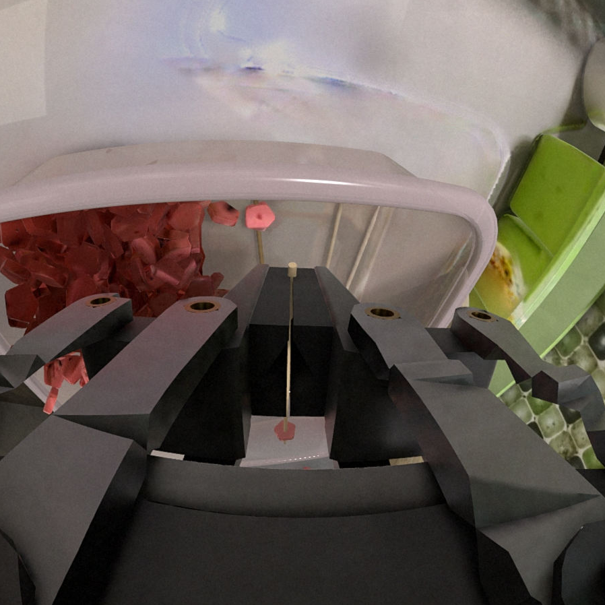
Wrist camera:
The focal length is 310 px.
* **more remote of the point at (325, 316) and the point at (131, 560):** the point at (325, 316)
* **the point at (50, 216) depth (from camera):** 9.1 cm
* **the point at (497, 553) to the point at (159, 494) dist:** 2.5 cm
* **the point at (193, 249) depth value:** 14.1 cm
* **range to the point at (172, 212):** 12.0 cm
